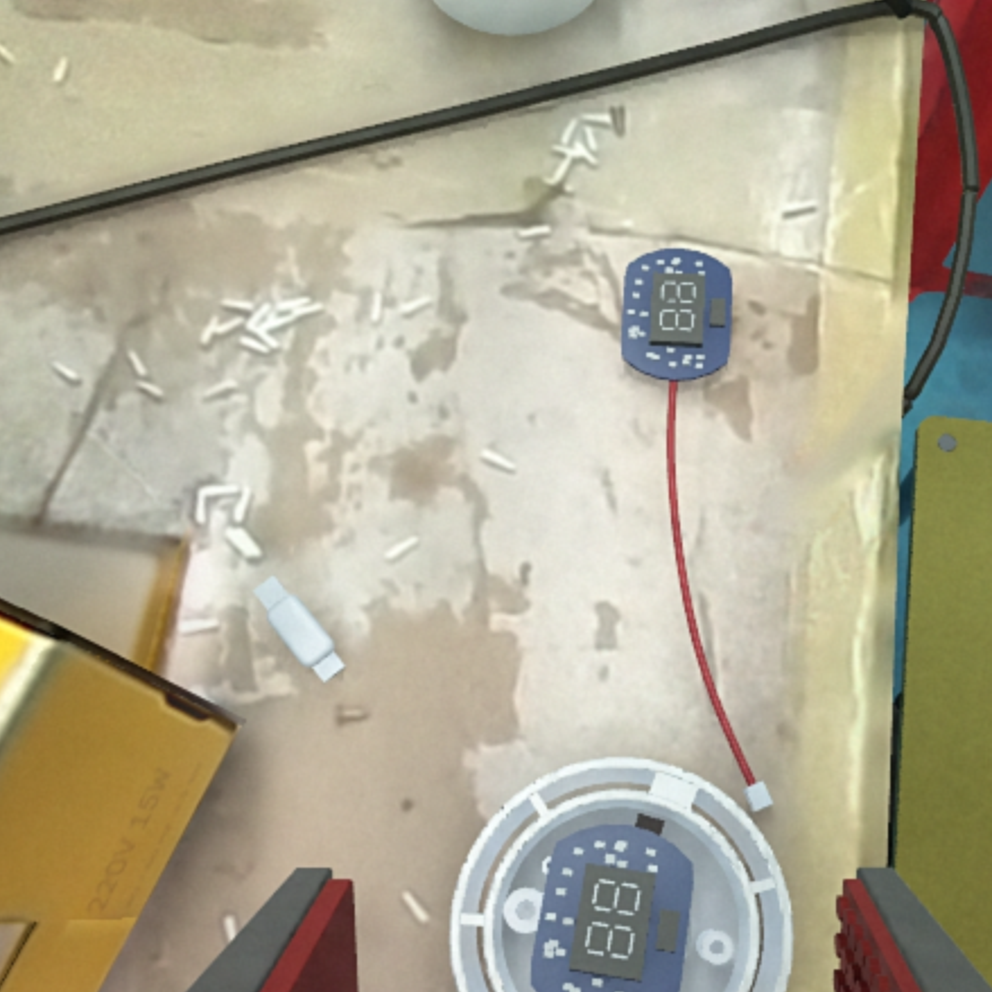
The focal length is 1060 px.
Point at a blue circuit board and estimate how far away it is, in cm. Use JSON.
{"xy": [624, 959], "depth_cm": 16.0}
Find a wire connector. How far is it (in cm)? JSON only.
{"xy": [758, 789], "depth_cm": 19.8}
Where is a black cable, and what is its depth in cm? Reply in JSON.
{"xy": [163, 184], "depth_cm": 23.3}
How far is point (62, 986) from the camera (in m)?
0.171
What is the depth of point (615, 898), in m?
0.164
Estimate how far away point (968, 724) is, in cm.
65.1
